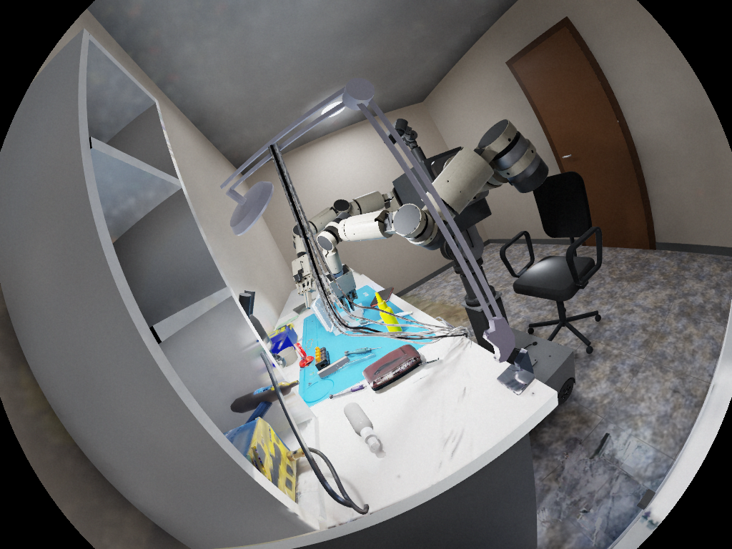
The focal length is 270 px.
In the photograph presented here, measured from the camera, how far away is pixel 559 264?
1.330 metres

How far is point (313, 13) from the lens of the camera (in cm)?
104.5

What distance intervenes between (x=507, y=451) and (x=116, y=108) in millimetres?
865

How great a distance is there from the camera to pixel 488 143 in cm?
51.3

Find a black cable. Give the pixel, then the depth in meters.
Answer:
(332, 494), 0.247 meters

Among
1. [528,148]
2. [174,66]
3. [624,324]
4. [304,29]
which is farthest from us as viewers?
[304,29]

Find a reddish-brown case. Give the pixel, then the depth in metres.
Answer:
(410, 362), 0.501 metres

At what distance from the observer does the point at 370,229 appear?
2.062ft

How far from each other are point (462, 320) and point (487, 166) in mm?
2031

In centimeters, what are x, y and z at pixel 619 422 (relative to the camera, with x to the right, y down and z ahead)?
(113.1, 65.9, 66.2)

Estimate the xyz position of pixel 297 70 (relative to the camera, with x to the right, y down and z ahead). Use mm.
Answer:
(-541, -1599, 1607)

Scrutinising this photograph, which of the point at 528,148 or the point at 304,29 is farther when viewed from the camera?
the point at 304,29

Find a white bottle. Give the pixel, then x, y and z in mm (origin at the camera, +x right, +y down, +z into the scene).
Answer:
(351, 413), at (-25, 240, 416)

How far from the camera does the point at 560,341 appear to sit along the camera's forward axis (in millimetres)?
1375

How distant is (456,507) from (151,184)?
0.670m

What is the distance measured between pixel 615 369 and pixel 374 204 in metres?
1.579

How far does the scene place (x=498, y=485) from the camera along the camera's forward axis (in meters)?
0.280

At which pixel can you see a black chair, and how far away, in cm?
(545,282), 126.1 cm

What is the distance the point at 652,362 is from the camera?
0.745 metres

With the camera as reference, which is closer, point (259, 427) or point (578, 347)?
point (259, 427)

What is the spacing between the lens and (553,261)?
4.573 ft
